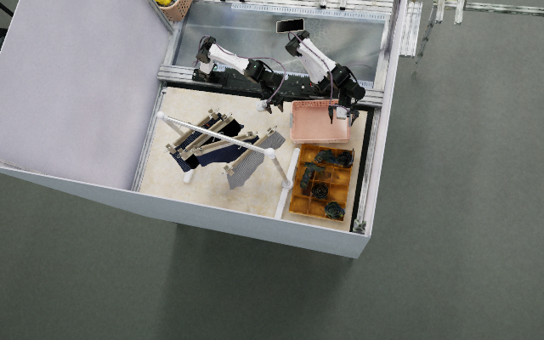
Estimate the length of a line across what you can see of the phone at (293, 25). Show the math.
True size ≈ 15.6 cm
Endpoints: (276, 27), (304, 24)
Size in the image = √((304 − 276)² + (27 − 24)²) = 28 px
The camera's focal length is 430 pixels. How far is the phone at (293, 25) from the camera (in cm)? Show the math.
Distance = focal length × true size ÷ size in the image = 430 × 15.6 ÷ 28 = 239.6 cm
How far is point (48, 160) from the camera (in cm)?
167.8
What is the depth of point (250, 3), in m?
2.410
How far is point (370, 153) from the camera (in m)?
2.135
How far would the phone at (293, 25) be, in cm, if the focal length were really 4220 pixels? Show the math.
Distance = focal length × true size ÷ size in the image = 4220 × 15.6 ÷ 28 = 2351.1 cm
